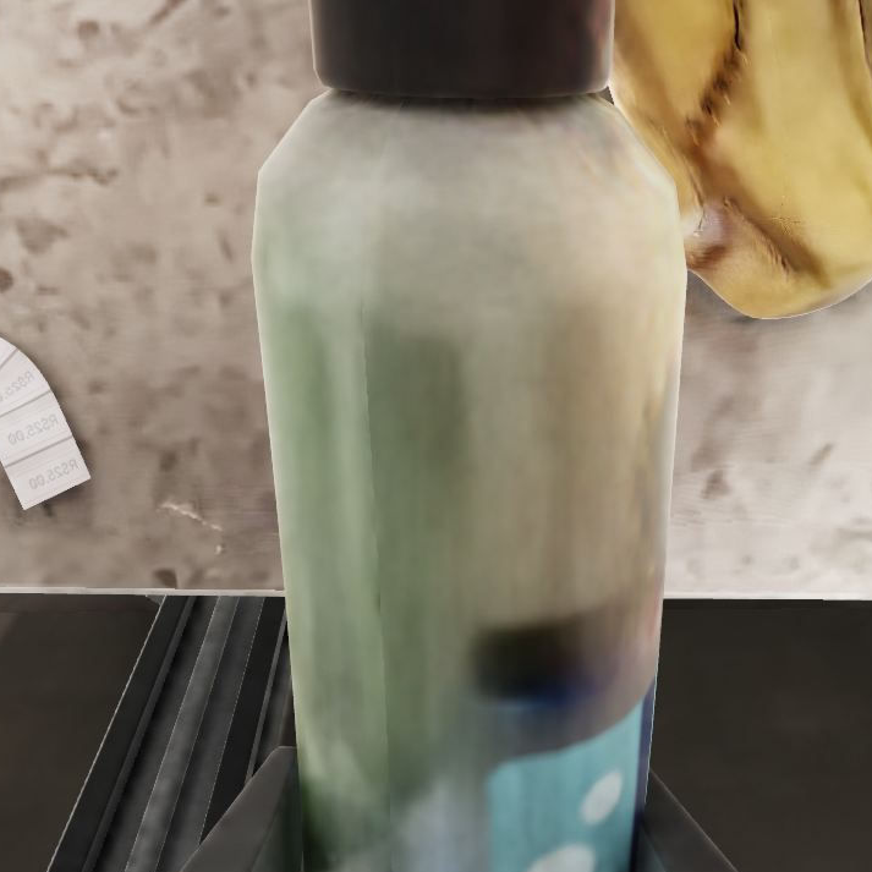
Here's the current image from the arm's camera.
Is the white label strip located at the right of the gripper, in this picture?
nope
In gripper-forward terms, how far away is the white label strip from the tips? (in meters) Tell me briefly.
0.158 m along the approach axis.
